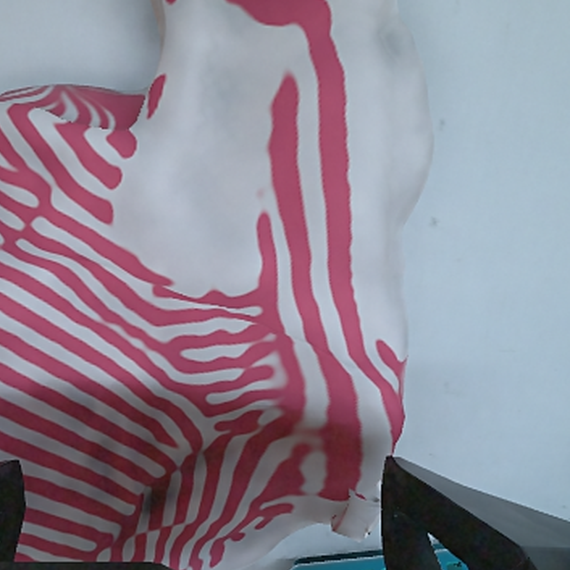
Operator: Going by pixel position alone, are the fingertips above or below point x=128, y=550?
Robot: Above
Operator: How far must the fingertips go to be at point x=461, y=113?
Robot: Around 5.4 inches
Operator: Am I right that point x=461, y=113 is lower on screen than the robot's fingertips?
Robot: No
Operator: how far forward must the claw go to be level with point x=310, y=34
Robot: Around 0.9 inches
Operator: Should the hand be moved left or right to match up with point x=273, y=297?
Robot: Right
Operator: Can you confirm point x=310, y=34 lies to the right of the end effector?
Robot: Yes
